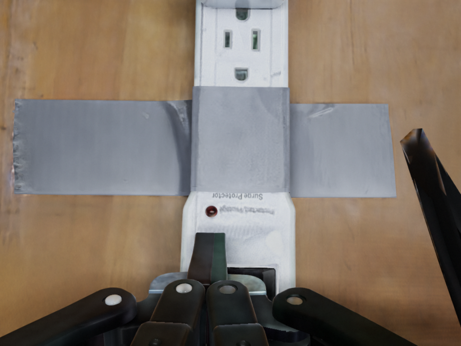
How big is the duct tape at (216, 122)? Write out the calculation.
Actual span ≈ 18.8 cm
Opposite edges: (13, 139), (392, 143)
Apparent span = sqrt((392 - 13)^2 + (143 - 139)^2) = 379 px
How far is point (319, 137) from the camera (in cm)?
25.9
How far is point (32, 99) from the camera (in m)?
0.261
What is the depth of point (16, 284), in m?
0.251
